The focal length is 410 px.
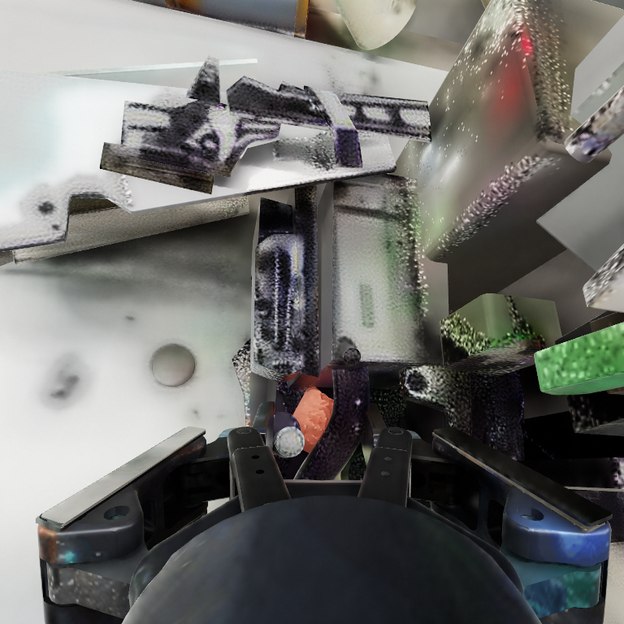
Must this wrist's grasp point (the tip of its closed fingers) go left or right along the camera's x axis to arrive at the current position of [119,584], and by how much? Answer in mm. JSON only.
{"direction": "left", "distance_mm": 45}

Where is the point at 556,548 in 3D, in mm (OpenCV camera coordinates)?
(56, 55, 95)

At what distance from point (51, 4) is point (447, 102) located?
35.9 centimetres

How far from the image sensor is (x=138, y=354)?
0.26 meters

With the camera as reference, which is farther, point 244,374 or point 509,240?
point 244,374

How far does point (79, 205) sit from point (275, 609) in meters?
0.28

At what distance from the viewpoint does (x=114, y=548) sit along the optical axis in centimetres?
9.6

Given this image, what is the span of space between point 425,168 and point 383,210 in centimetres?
3.2

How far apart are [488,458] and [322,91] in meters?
0.15

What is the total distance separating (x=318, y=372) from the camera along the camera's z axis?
191 mm

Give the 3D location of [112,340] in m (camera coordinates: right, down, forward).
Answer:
(-0.127, 0.018, 0.261)

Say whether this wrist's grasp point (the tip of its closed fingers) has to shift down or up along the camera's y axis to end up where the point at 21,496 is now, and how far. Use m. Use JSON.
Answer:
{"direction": "down", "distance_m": 0.048}

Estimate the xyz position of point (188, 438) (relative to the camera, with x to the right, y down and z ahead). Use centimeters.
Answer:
(-4.3, 4.3, 14.1)

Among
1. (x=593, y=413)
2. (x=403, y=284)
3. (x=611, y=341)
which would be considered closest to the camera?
(x=611, y=341)

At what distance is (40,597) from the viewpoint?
21.0cm

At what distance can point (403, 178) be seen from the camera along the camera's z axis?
218mm

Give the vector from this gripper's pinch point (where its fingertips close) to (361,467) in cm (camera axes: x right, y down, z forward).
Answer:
(2.4, 3.1, 2.2)

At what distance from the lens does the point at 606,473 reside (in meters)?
0.13

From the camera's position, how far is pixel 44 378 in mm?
245

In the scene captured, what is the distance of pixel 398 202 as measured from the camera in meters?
0.21

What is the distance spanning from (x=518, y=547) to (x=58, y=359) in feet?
0.84

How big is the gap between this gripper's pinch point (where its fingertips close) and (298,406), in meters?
0.02

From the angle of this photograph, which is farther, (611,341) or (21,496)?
(21,496)

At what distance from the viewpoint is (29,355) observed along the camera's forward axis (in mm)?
248

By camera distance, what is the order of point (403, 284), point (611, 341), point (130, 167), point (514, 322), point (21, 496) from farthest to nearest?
point (21, 496) → point (403, 284) → point (130, 167) → point (514, 322) → point (611, 341)

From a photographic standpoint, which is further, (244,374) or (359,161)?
(244,374)

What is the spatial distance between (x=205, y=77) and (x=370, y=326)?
11.8 cm
